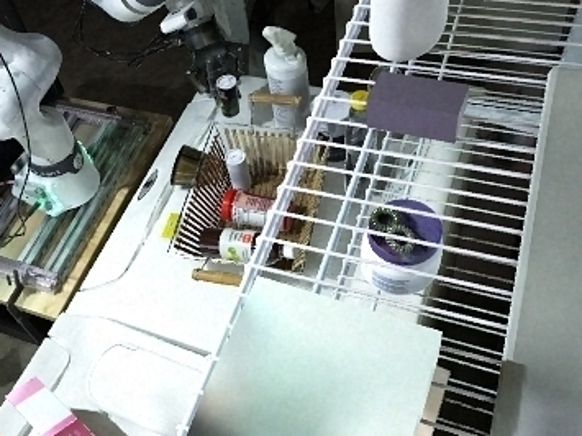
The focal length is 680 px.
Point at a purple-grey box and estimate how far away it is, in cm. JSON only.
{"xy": [425, 117], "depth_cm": 52.5}
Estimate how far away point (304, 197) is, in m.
1.382
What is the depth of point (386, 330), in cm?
41.5
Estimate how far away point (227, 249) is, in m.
1.277
